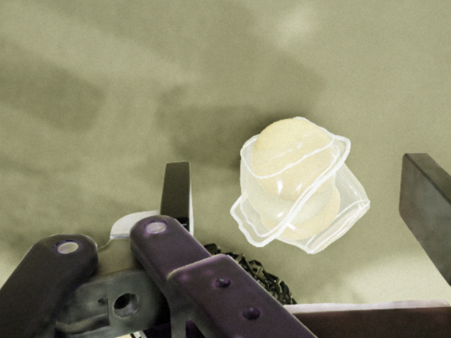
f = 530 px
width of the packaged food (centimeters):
3.9
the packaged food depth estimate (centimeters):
15.1
